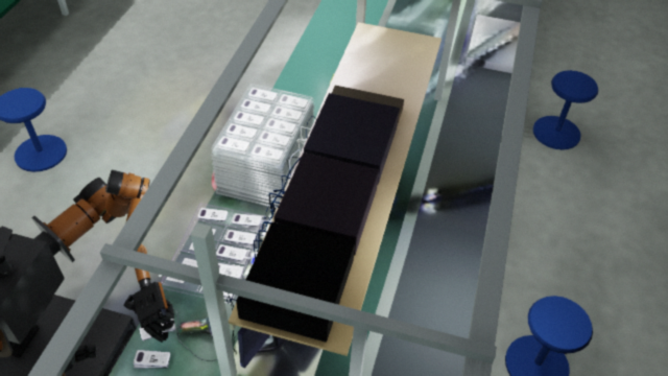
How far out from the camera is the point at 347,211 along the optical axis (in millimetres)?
2532

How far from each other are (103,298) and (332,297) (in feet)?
2.468

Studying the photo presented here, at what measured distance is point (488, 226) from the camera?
2309 millimetres

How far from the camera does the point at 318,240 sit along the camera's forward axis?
2436mm

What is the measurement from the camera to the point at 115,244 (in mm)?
2208

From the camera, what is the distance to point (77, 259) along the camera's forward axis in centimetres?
390.7

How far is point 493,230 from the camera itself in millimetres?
2297

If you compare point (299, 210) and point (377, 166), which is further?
point (377, 166)

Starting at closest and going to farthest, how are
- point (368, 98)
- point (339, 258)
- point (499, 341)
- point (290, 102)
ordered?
point (339, 258), point (368, 98), point (290, 102), point (499, 341)

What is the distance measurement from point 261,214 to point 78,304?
4.190ft

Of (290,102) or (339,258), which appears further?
(290,102)

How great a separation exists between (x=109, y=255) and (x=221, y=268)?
0.895 meters

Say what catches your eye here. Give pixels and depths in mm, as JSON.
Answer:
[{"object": "tray", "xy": [255, 141], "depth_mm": 3131}, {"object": "black box", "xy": [350, 118], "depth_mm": 2887}]

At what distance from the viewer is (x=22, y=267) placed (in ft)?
8.505

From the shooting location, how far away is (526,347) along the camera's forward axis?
11.731ft

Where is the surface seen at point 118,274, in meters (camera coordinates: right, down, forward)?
(-0.703, 0.281, 2.131)

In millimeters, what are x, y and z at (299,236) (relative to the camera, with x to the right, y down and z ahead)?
(-131, 182, 2446)

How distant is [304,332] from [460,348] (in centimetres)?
58.3
